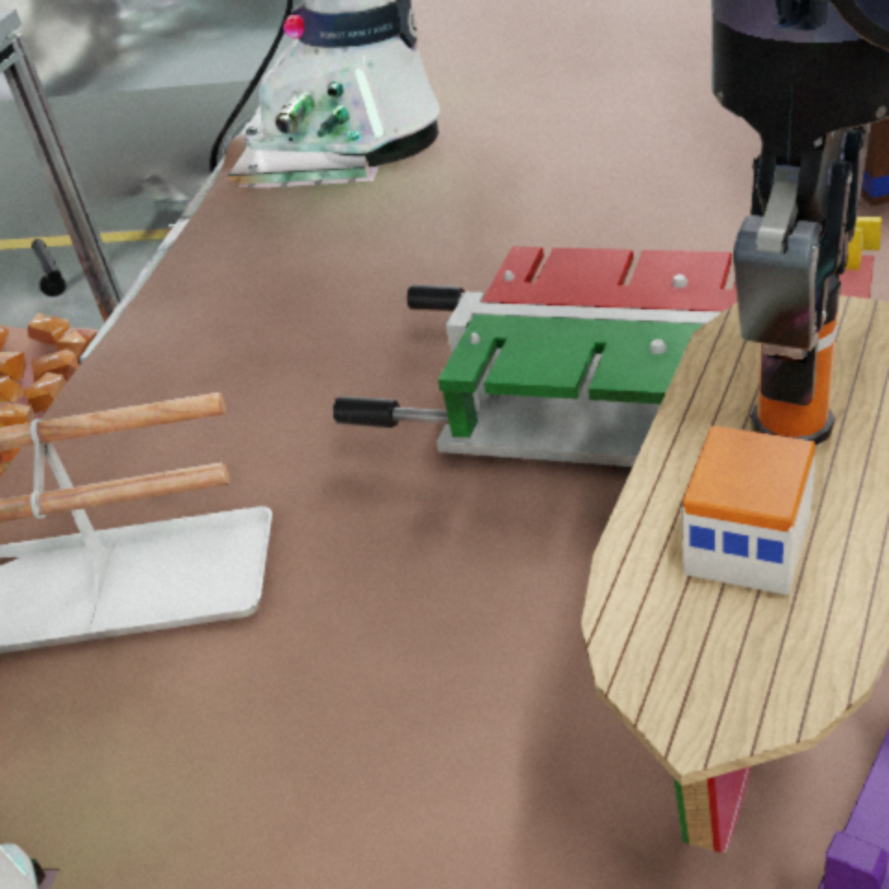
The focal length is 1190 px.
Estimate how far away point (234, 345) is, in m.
1.073
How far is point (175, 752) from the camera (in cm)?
71.1
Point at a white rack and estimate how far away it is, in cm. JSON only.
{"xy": [165, 588], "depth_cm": 82.4}
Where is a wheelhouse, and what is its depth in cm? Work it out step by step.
Position in the image: (730, 523)
Opposite edges: (731, 583), (761, 433)
Size in the image = sqrt((761 - 731)^2 + (583 - 433)^2) = 153 px
Actual size: about 6.0 cm
Depth = focal length * actual size / size in the image = 1190 * 6.0 / 153 = 46.7 cm
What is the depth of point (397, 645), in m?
0.759
